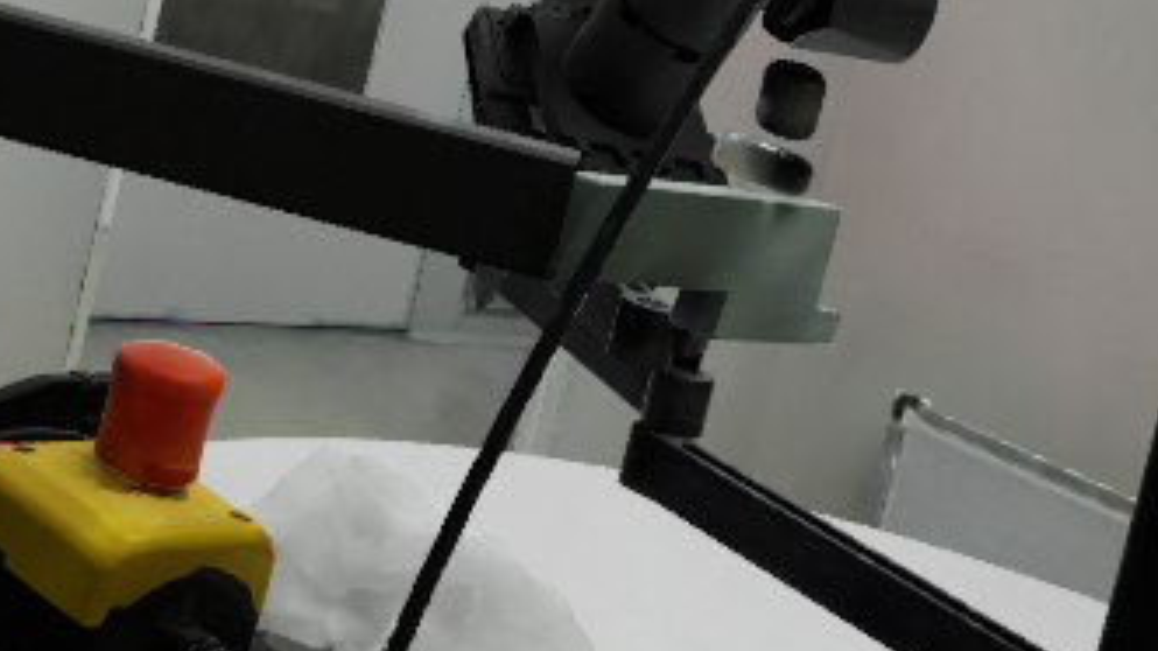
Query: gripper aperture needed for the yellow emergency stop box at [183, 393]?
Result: 3.4 centimeters
